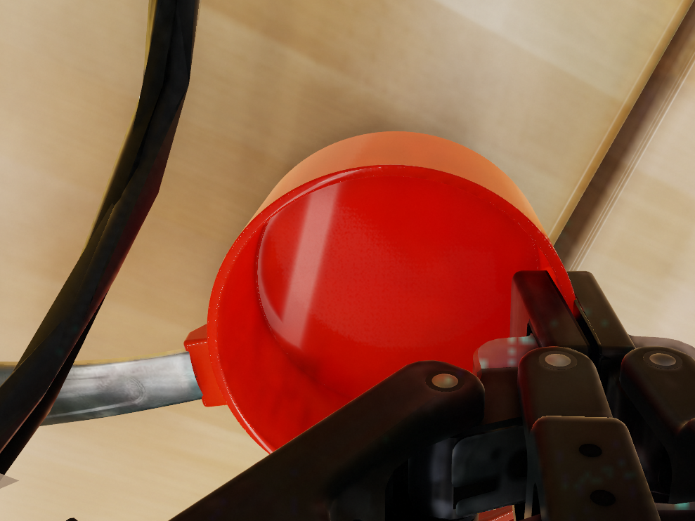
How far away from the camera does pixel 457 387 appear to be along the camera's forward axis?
0.386 ft

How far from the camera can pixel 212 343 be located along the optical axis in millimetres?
161

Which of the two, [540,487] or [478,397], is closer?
[540,487]

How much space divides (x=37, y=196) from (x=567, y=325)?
0.134 m

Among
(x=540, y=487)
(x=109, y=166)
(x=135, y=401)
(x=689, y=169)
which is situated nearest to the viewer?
(x=540, y=487)

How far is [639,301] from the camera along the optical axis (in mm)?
237

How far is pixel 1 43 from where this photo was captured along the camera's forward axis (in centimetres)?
19.0

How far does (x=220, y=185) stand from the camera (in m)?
0.209

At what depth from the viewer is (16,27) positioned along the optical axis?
189 mm

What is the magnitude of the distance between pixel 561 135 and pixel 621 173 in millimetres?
22

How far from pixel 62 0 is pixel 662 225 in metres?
0.168

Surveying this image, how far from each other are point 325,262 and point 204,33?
6.2cm

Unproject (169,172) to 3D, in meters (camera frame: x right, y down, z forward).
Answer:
(-0.045, -0.022, 0.206)

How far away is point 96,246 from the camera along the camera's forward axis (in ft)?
0.363

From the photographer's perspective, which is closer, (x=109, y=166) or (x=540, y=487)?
(x=540, y=487)

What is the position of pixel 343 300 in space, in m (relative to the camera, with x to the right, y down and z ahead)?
(-0.001, 0.009, 0.191)

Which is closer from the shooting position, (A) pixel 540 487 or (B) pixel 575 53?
(A) pixel 540 487

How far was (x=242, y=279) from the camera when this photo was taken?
17.8 cm

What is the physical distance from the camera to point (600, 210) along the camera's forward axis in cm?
22.6

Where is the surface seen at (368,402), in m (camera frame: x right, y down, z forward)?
(0.003, 0.020, 0.114)

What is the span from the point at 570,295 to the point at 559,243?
9.2 cm

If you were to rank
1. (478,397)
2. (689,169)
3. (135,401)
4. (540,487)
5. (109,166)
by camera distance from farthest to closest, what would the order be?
(689,169) > (109,166) > (135,401) > (478,397) > (540,487)

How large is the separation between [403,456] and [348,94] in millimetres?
118
